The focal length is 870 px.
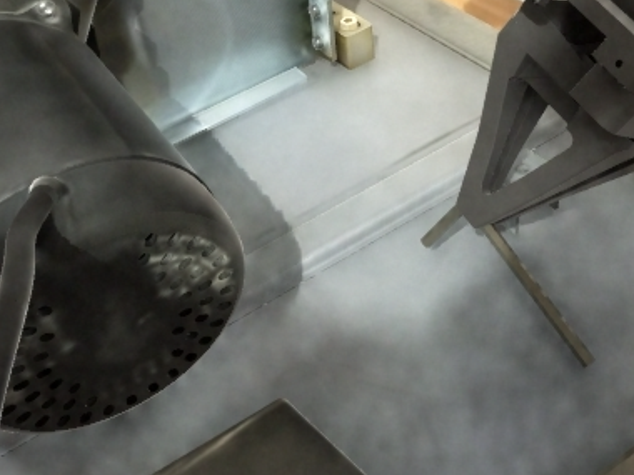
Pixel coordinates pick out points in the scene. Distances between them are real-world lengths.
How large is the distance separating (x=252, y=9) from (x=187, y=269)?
228mm

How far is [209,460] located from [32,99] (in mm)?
131

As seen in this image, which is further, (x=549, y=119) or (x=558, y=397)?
(x=549, y=119)

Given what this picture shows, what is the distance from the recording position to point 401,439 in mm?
324

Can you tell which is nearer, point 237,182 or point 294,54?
point 237,182

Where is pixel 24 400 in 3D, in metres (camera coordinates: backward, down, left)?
(-0.272, 0.051, 0.092)

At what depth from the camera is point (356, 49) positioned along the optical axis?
0.499 metres

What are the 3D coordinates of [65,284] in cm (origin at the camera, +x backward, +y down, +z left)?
(-25.3, 1.4, 7.3)

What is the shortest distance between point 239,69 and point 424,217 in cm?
14.6

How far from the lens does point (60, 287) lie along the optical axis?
0.252m

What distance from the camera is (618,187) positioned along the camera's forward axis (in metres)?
0.407

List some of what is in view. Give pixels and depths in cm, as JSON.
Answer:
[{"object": "thick black cable", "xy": [14, 275], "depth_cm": 19.7}, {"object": "hex key", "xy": [516, 262], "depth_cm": 34.9}]

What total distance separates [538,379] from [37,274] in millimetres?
192

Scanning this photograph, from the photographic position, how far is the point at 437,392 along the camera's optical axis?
33.7cm

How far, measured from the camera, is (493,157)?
348 millimetres

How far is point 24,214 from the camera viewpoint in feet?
0.776

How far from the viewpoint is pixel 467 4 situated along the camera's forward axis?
546 millimetres

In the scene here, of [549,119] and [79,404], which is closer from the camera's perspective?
[79,404]
